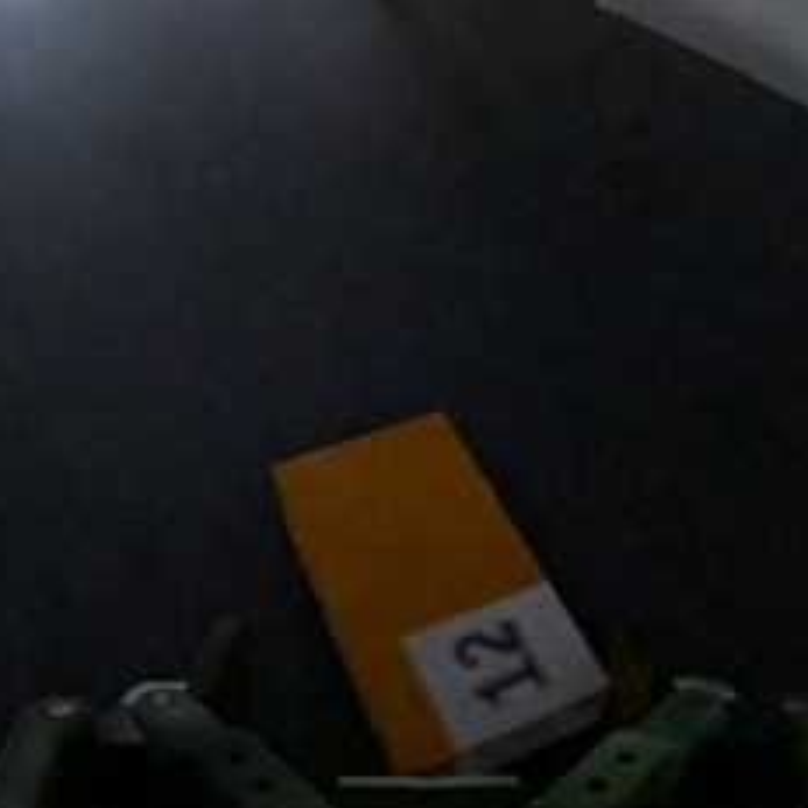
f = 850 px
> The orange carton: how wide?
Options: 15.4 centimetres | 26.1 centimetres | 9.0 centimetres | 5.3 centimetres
5.3 centimetres
